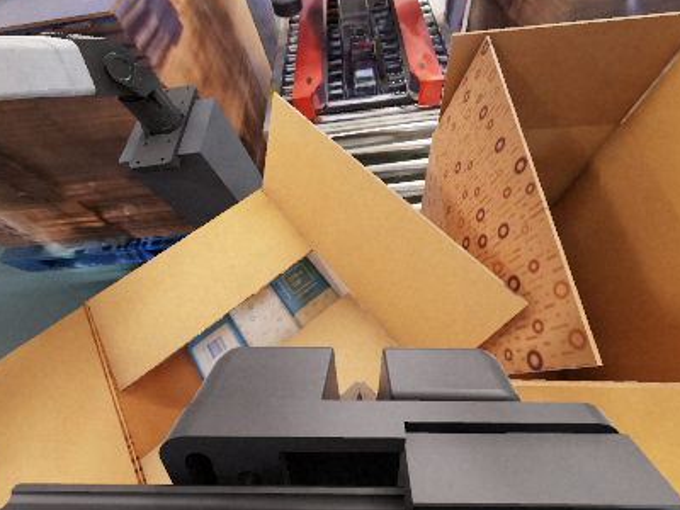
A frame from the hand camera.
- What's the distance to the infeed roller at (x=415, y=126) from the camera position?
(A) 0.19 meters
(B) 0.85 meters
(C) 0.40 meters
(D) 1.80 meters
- B
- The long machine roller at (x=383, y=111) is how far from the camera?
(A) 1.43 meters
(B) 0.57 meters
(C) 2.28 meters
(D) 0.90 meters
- D
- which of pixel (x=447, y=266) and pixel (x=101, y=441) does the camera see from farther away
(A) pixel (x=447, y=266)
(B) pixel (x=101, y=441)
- B
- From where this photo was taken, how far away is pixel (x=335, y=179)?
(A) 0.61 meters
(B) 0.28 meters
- B
